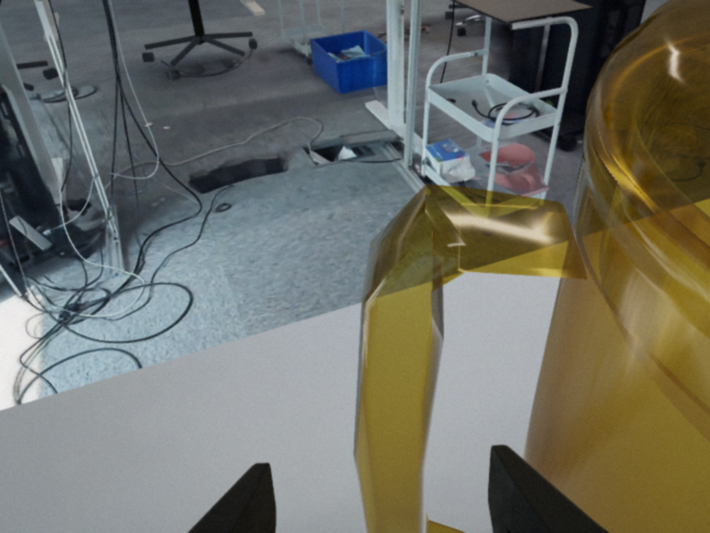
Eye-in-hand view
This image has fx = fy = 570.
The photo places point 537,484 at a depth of 0.086 meters.
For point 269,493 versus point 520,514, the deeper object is point 269,493.
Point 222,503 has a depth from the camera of 0.091 meters.
